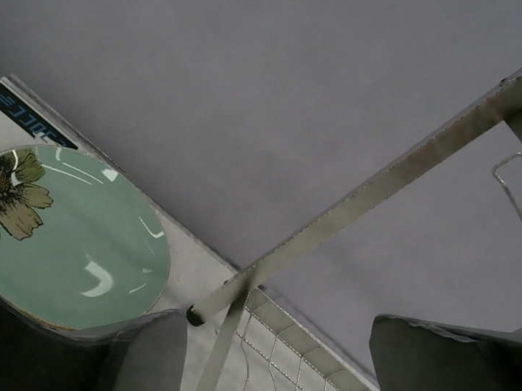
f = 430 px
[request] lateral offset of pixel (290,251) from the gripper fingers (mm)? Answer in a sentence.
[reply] The off-center distance of pixel (290,251) from the gripper centerline is 33 millimetres to the right.
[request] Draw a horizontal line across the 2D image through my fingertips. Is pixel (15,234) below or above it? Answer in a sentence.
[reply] Pixel (15,234) appears above the fingertips in the 2D image.
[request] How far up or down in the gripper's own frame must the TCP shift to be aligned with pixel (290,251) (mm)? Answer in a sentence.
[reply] For the arm to point straight at pixel (290,251), its up/down shift in the tool frame is 156 millimetres down.
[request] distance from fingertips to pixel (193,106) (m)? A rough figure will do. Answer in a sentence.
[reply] The gap from the gripper tips to pixel (193,106) is around 0.41 metres.
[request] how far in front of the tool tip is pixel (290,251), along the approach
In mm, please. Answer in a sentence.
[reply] Only counting the approach direction, pixel (290,251) is forward of the fingertip plane by 219 millimetres.
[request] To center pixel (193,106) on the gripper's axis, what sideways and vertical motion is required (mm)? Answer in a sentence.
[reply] Aligning the claw with pixel (193,106) in the gripper's own frame takes 66 millimetres to the left and 85 millimetres down.
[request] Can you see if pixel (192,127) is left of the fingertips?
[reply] yes
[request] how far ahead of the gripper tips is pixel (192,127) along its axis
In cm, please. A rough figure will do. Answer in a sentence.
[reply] To be level with pixel (192,127), the gripper must still advance 39 centimetres.
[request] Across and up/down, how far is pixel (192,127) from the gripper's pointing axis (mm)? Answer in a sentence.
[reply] The alignment correction needed for pixel (192,127) in the tool frame is 70 millimetres to the left and 110 millimetres down.
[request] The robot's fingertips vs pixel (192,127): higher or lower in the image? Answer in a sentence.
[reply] The robot's fingertips are lower in the image.
